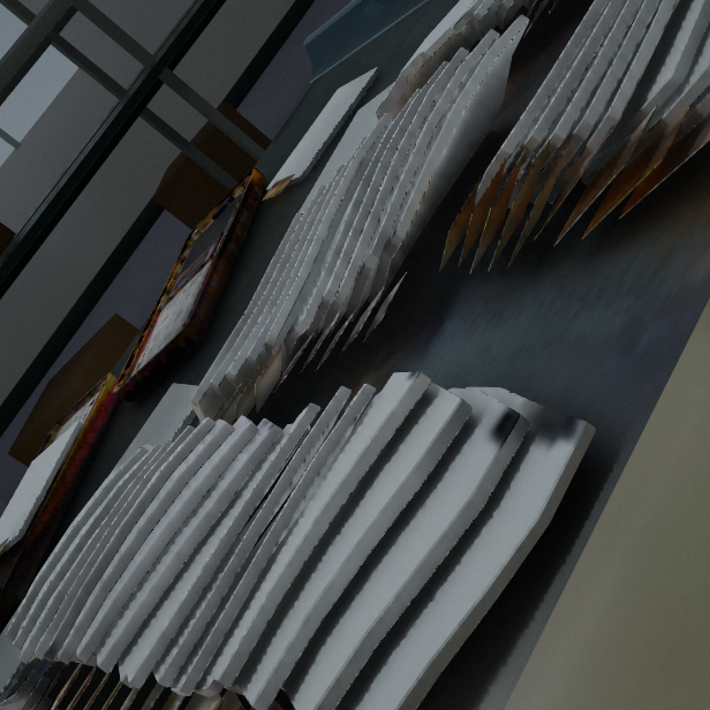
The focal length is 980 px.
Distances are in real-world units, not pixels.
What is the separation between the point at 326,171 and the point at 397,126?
13.1 centimetres

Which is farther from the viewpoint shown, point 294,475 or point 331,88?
point 331,88

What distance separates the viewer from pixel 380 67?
411 millimetres

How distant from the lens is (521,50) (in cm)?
27.8

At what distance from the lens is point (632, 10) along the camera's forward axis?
0.175 m

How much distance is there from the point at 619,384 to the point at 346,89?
306 millimetres

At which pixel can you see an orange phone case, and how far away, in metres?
[165,334], 0.380 metres

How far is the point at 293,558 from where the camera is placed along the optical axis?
0.144 meters

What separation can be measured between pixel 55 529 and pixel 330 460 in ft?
0.705

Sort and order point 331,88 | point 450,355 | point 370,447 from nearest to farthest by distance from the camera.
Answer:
1. point 370,447
2. point 450,355
3. point 331,88

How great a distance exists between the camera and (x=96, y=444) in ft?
1.268

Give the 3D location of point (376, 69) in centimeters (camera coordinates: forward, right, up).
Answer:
(40.1, 0.9, 11.7)

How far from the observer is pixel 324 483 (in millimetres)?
154

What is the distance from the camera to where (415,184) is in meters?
0.205

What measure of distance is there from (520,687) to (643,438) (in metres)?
0.037

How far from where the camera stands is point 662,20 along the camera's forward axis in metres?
0.163

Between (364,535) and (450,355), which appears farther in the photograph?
(450,355)

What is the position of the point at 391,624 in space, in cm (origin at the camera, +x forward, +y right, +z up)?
(13.1, 0.5, -3.6)
